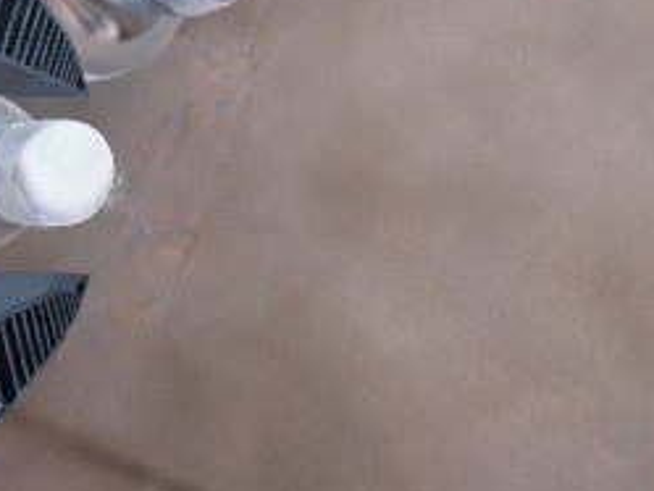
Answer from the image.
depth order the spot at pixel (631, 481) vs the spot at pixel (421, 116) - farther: spot at pixel (421, 116)
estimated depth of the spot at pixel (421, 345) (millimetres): 159
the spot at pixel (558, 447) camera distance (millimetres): 135
